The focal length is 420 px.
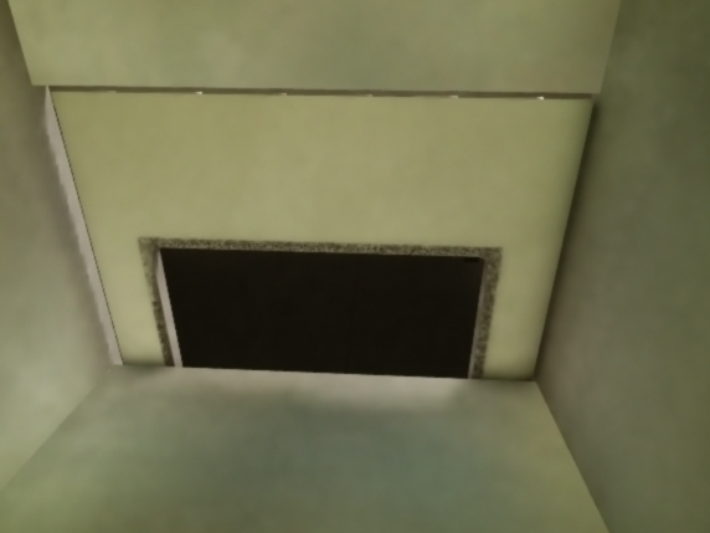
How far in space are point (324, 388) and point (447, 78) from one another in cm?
20.8

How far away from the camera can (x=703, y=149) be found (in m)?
0.147

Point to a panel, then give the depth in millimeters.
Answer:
[256, 219], 260 millimeters

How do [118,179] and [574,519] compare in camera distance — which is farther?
[118,179]

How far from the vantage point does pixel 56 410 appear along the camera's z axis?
10.42 inches

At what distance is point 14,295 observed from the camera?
230mm

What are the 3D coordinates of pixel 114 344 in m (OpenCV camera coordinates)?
(-0.180, 0.058, 0.320)

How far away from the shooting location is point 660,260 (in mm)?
169

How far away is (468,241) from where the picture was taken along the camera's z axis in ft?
0.847

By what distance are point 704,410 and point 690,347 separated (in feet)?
0.071

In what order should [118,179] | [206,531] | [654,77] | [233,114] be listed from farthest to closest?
[118,179]
[233,114]
[206,531]
[654,77]

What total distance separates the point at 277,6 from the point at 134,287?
0.197 metres

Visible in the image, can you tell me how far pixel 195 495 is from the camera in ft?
0.726

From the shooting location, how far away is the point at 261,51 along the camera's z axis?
219 millimetres

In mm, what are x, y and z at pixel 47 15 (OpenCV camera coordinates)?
(-160, -131, 218)

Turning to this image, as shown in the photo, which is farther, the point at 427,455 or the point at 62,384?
the point at 62,384

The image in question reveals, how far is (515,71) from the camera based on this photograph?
21.6cm

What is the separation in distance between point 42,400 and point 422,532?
22.6 centimetres
